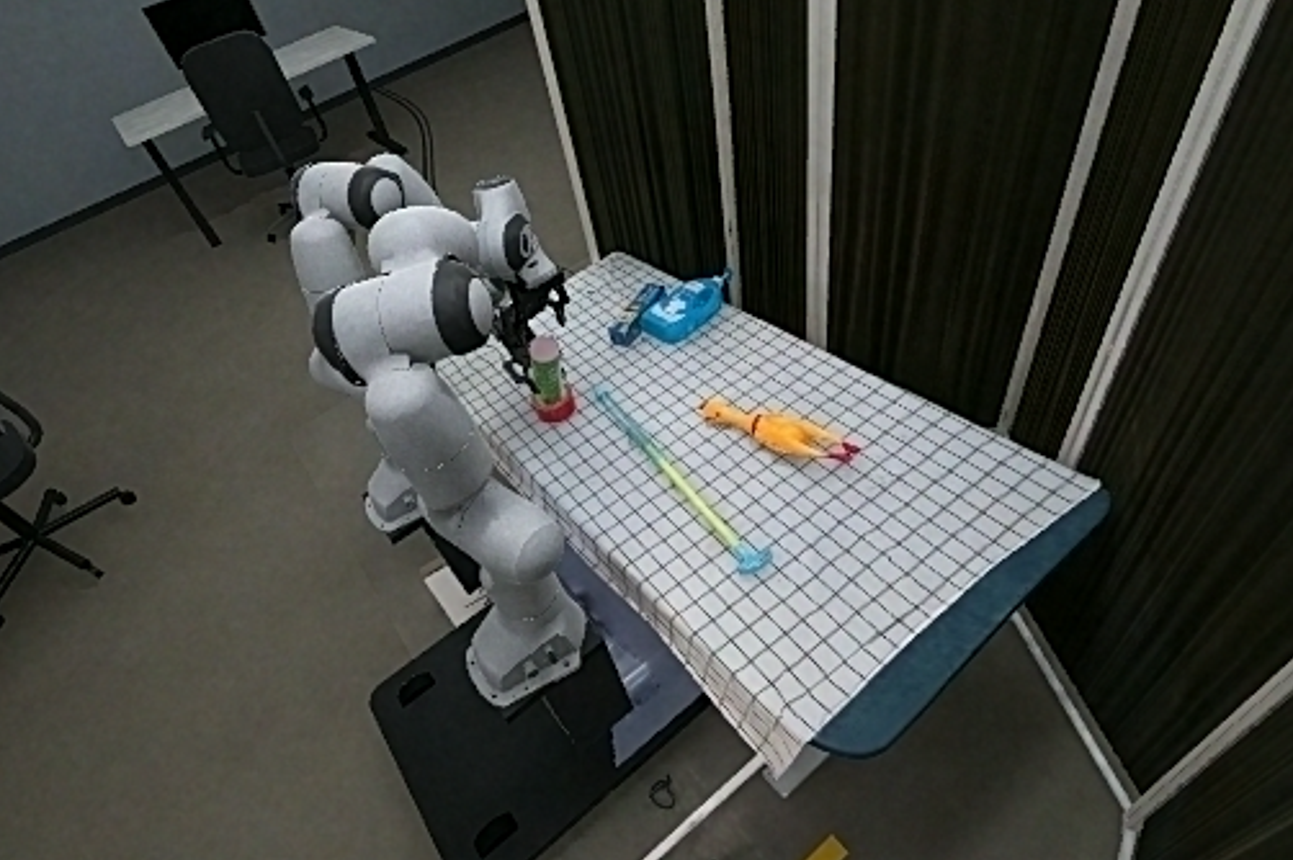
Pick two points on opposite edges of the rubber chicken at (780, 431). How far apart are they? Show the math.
True span: about 33.5 cm
Edges: (702, 404), (852, 457)
Span in the image = sqrt((852 - 702)^2 + (457 - 404)^2) = 159 px
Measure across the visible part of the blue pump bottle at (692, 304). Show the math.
True span: about 22.8 cm
Edges: (650, 334), (720, 285)
Span in the image = sqrt((720 - 650)^2 + (334 - 285)^2) = 85 px
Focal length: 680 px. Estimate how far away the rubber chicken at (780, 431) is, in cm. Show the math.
Depth = focal length * true span / span in the image = 680 * 33.5 / 159 = 143.3 cm
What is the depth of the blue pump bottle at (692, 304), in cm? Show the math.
Depth = focal length * true span / span in the image = 680 * 22.8 / 85 = 182.4 cm
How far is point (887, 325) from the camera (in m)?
1.785
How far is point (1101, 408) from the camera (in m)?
1.194
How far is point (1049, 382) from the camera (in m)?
1.531
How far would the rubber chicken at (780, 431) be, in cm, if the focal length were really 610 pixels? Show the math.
Depth = focal length * true span / span in the image = 610 * 33.5 / 159 = 128.5 cm
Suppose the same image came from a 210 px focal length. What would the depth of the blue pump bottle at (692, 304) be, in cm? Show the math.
Depth = focal length * true span / span in the image = 210 * 22.8 / 85 = 56.3 cm
